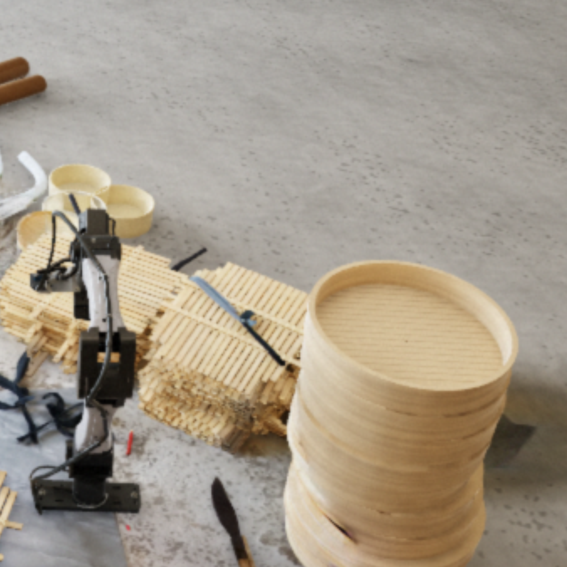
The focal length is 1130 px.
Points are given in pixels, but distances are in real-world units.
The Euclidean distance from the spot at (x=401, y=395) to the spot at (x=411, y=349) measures 16 cm.
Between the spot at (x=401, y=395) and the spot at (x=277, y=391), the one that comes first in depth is the spot at (x=401, y=395).
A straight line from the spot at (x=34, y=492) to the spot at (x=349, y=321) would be 67 cm long.
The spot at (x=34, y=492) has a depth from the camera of 207 cm.
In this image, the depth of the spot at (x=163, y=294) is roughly 249 cm.
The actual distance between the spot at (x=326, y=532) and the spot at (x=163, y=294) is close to 72 cm.
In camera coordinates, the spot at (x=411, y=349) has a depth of 191 cm.
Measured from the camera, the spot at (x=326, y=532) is 201 cm away.
